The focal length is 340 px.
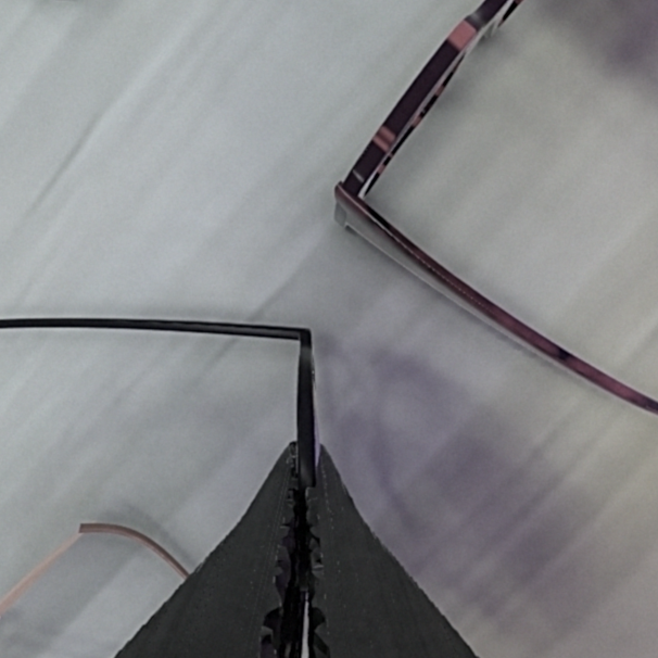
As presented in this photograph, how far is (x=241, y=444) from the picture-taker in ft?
0.43

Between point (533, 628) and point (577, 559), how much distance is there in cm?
3.1

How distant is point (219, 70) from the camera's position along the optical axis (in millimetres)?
120

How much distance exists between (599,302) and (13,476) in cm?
23.2

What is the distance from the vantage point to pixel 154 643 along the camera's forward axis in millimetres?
36

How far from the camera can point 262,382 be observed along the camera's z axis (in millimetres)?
130

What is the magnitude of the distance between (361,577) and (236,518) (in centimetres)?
10.6

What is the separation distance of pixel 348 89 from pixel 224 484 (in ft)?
0.51

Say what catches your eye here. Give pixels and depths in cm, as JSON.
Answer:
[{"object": "black sunglasses", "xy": [245, 329], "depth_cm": 9.9}]

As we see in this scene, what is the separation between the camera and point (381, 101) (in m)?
0.12

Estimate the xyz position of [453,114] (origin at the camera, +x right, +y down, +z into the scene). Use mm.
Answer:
(45, -79, 121)

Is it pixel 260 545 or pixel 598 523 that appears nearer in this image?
pixel 260 545

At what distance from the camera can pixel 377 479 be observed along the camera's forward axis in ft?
0.44

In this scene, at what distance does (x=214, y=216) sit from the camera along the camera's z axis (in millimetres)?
125

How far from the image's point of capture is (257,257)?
12.6 centimetres

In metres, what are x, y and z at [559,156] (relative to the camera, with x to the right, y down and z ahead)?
(0.083, -0.063, 0.122)
